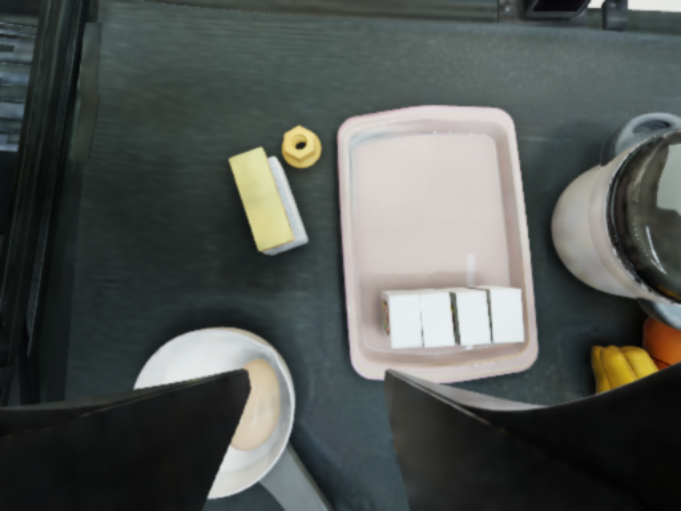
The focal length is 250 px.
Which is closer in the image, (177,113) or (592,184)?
(592,184)

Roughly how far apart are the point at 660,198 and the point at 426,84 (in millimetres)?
181

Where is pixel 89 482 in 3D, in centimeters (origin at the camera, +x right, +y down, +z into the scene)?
(-4.0, 3.6, 4.0)

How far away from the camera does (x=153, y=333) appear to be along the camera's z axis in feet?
0.709

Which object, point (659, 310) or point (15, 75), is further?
point (15, 75)

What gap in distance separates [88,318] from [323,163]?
0.803 feet

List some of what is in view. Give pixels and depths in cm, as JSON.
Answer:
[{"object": "yellow slab", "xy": [258, 173], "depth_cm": 18.9}, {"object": "white pot", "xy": [593, 241], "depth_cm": 17.0}, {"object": "white rectangular block", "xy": [402, 325], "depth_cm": 17.5}]

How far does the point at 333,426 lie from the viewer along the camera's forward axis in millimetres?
209

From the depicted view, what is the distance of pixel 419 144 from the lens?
22.0cm

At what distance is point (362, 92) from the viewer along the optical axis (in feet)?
0.741

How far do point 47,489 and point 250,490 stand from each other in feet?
0.782

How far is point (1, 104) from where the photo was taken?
0.231 metres

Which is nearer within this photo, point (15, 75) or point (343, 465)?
point (343, 465)

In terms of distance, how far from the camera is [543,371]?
0.685ft

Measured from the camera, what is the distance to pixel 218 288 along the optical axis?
21.7 cm

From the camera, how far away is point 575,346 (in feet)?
0.688

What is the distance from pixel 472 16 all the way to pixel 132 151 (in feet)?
1.088

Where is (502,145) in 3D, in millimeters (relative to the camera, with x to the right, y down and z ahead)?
(137, -93, 214)
